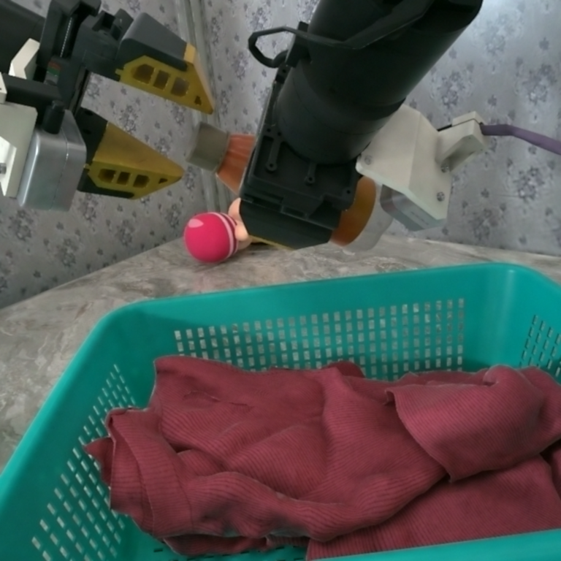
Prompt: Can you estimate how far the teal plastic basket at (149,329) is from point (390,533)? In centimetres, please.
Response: About 23.6 cm

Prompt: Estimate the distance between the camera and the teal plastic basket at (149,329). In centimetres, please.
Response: About 40.3 cm

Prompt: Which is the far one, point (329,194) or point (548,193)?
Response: Point (548,193)

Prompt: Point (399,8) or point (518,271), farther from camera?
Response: Point (518,271)

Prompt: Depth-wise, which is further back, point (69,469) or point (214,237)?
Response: Point (214,237)

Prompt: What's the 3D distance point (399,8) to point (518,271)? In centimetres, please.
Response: About 27.9 cm

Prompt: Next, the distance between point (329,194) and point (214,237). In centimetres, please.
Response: About 49.8 cm

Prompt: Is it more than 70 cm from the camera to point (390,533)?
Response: No

